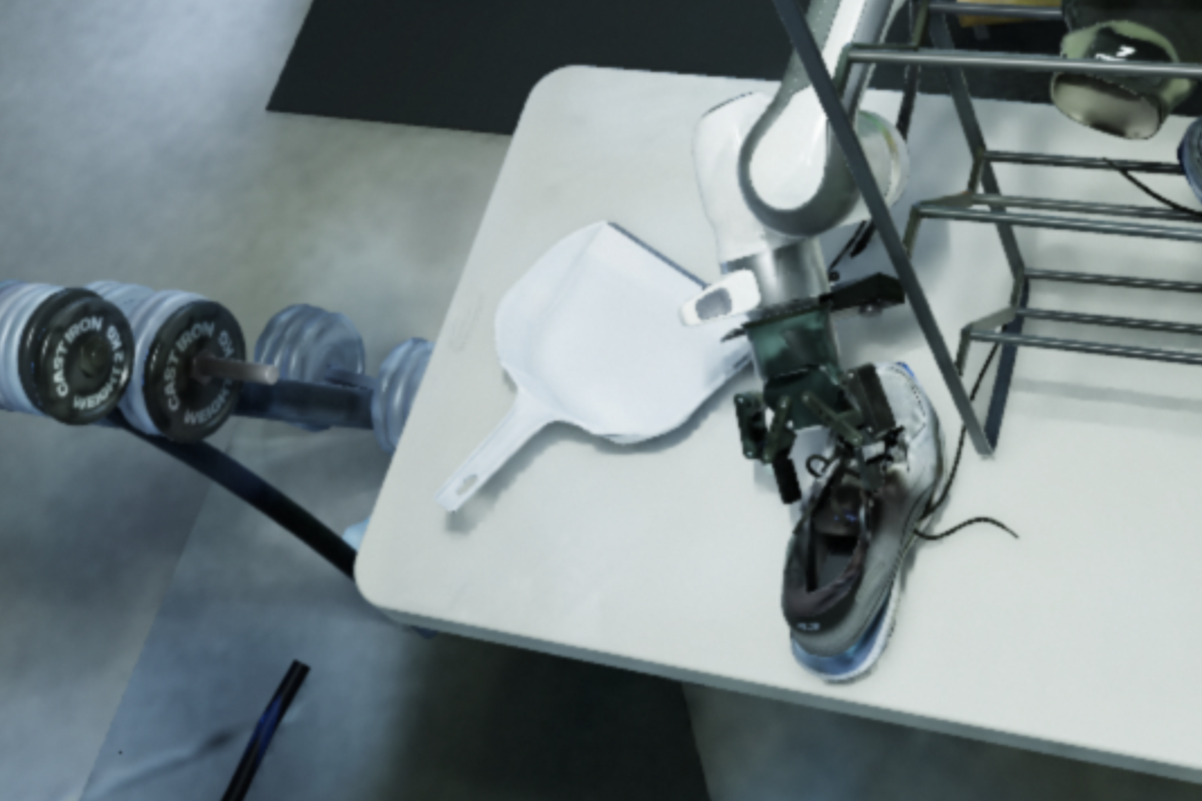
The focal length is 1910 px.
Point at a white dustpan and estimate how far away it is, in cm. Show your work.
Location: (613, 320)
Opposite edges: (437, 501), (687, 270)
Size in the image = √((687 − 437)² + (501 − 270)²) = 340 px
Physical size ≈ 33.0 cm
Depth = focal length × physical size / size in the image = 1910 × 33.0 / 340 = 185.4 cm
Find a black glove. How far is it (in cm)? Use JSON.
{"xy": [1142, 7], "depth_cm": 130.4}
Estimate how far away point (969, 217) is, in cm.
138.6
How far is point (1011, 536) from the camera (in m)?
1.67
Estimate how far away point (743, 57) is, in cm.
306.1
